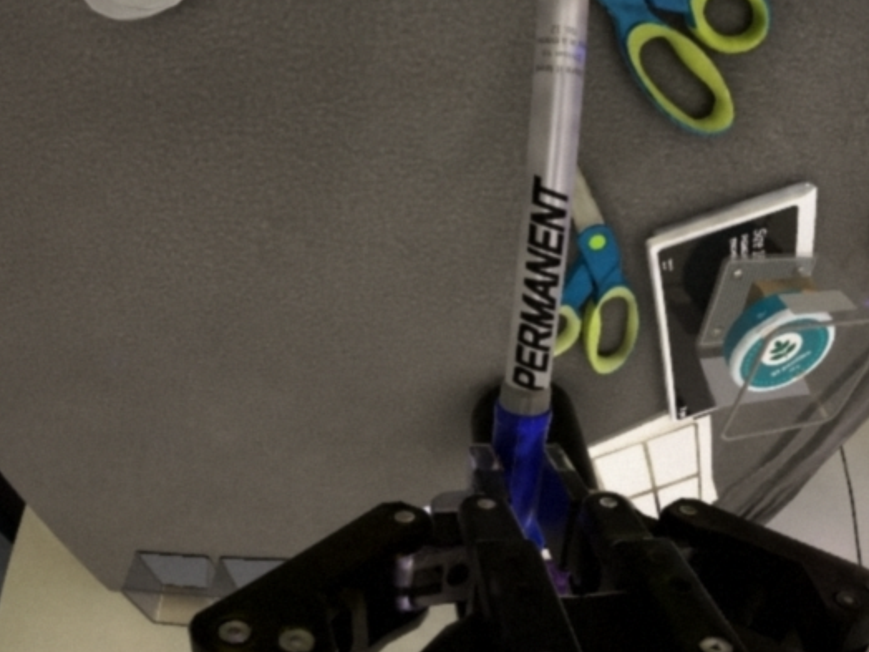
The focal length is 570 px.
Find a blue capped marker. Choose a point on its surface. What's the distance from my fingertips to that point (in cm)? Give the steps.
Where the fingertips would meet: pixel (513, 475), depth ≈ 17.0 cm
Blue capped marker: pixel (569, 53), depth ≈ 11.9 cm
Ahead = object depth - fingertip depth = 11.9 - 17.0 = -5.1 cm
Right of the fingertips ≈ 0.8 cm
Down from the fingertips ≈ -10.7 cm
Distance = √(ahead² + right² + down²) = √((-5.1)² + 0.8² + (-10.7)²) = 11.9 cm
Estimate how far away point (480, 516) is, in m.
0.117
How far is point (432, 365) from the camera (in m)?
0.395
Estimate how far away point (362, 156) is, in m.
0.279
